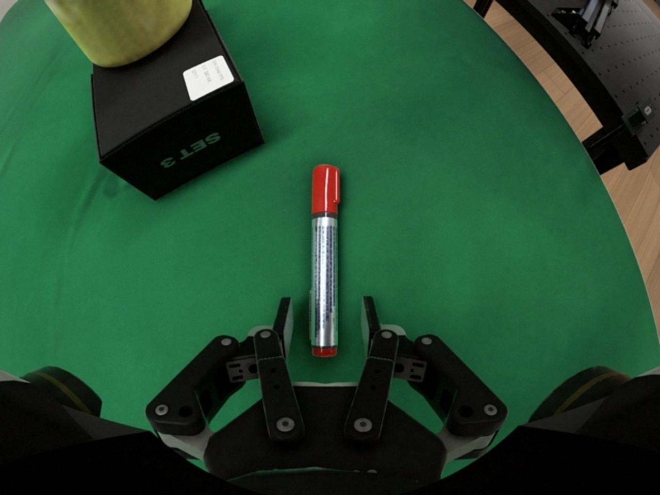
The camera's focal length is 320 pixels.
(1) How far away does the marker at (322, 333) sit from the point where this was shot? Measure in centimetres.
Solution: 19.1 centimetres
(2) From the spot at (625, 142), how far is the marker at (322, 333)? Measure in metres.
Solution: 0.384 metres
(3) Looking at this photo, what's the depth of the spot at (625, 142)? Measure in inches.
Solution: 9.2 inches
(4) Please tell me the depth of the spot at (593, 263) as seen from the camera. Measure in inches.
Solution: 8.7 inches
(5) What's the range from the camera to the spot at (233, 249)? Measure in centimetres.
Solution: 21.6 centimetres
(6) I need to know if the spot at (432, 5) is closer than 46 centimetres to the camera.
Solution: Yep
